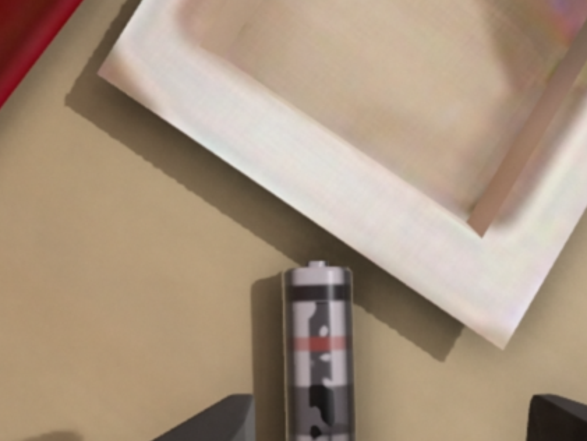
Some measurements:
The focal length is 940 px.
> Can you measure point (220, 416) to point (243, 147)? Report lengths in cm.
Approx. 5.6 cm
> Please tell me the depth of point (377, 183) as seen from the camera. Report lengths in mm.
Approx. 136 mm
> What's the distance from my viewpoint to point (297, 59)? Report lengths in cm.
Approx. 14.7 cm
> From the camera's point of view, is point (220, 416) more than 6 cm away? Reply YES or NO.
YES
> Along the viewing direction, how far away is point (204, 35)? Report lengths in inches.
Approx. 5.4 in
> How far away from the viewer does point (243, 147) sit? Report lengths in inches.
Approx. 5.4 in
